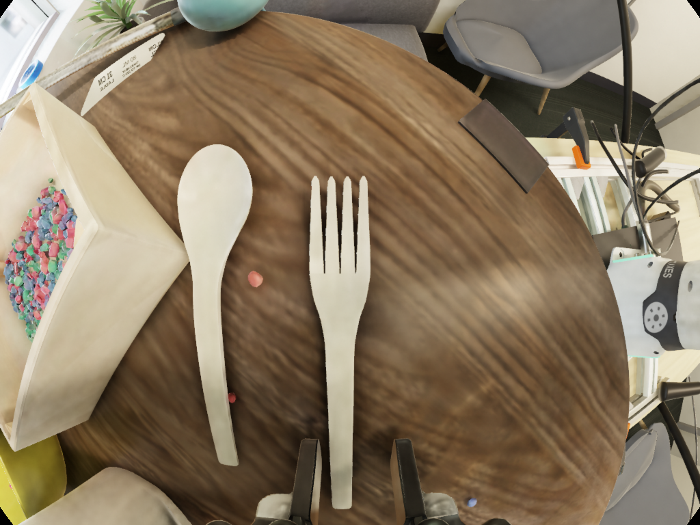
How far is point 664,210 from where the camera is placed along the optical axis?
15.71 inches

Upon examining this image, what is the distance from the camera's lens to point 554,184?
128 mm

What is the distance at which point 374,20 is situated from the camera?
0.862m

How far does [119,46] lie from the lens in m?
0.122

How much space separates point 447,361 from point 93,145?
20.3cm

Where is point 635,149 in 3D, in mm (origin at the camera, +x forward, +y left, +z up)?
(229, -365, 145)

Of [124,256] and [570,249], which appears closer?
[124,256]

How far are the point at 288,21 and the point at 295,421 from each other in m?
0.220

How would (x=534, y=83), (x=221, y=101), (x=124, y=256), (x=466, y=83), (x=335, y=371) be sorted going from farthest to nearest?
(x=466, y=83) → (x=534, y=83) → (x=221, y=101) → (x=335, y=371) → (x=124, y=256)

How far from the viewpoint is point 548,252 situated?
12.4cm

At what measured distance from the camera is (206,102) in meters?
0.130

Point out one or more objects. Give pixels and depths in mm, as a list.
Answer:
- loose gravel (18, 256): 104 mm
- beige spoon (214, 233): 118 mm
- potted plant (137, 20): 475 mm
- beige fork (339, 304): 114 mm

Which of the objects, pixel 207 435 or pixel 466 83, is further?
pixel 466 83

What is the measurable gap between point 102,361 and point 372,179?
152mm

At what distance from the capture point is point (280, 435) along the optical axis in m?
0.113

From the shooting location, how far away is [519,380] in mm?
117

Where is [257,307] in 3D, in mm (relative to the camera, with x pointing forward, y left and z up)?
(119, 39, -19)

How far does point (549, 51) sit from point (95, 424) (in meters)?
1.719
